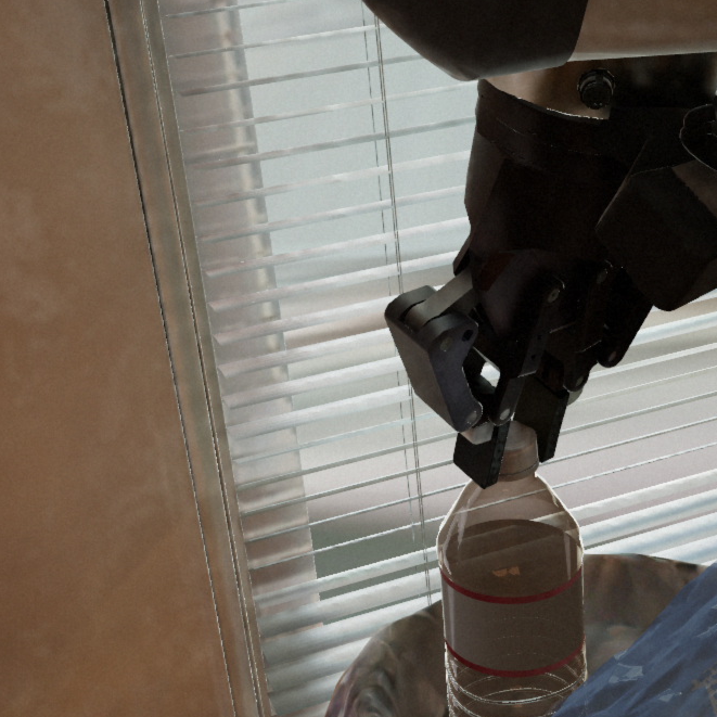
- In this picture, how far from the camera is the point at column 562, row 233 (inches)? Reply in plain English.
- Approximately 17.1 inches.
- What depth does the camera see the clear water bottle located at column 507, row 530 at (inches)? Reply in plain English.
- About 21.0 inches.
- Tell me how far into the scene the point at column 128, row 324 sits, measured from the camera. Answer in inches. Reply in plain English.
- The point at column 128, row 324 sits about 25.8 inches away.
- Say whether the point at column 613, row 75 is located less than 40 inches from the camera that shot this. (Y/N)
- Y
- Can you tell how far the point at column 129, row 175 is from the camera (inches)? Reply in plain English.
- Its depth is about 24.8 inches.
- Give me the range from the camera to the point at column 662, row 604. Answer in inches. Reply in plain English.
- Depth: 25.6 inches.
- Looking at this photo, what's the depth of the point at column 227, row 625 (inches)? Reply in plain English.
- Looks like 29.3 inches.
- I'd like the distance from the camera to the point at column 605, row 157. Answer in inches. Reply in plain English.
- It's 16.3 inches away.
